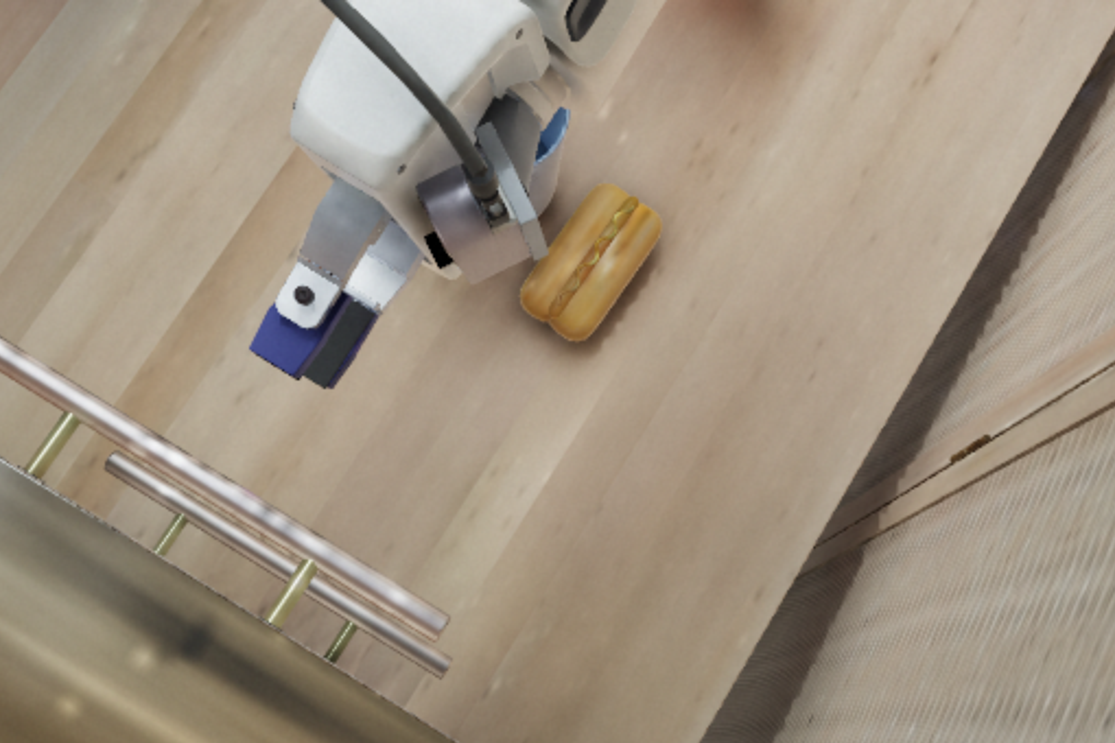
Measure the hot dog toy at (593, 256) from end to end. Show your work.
Physical size ~ 9.2 cm
Edge pixels: (548, 321), (636, 197)
Apparent size = sqrt((636 - 548)**2 + (321 - 197)**2) = 152 px
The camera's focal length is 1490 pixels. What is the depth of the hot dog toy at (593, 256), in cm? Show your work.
Distance = focal length * physical size / apparent size = 1490 * 9.2 / 152 = 90.2 cm
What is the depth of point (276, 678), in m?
0.39
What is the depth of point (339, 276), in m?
0.49
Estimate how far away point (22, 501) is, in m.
0.39
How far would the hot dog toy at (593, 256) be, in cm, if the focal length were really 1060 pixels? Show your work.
Distance = focal length * physical size / apparent size = 1060 * 9.2 / 152 = 64.2 cm
